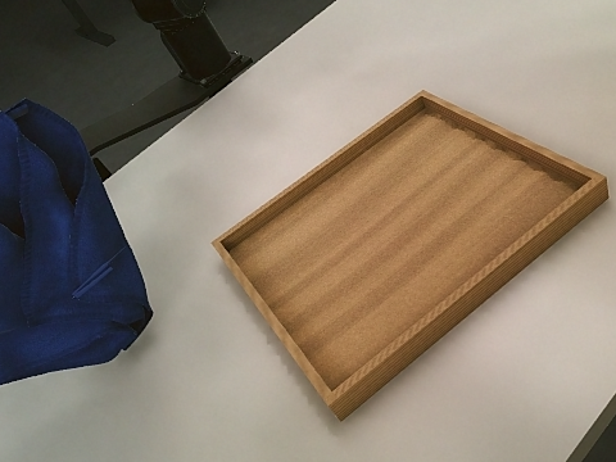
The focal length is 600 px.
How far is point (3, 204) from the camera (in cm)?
48.7
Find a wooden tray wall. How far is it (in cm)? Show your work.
Pixel: (489, 276)
Edge pixels: (332, 410), (606, 181)
Apparent size = √((606 − 332)² + (410 − 181)²) = 357 px
True size ≈ 28.9 cm
Distance = focal length × true size / apparent size = 600 × 28.9 / 357 = 48.6 cm
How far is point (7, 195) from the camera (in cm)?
48.6
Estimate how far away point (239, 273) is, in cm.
57.9
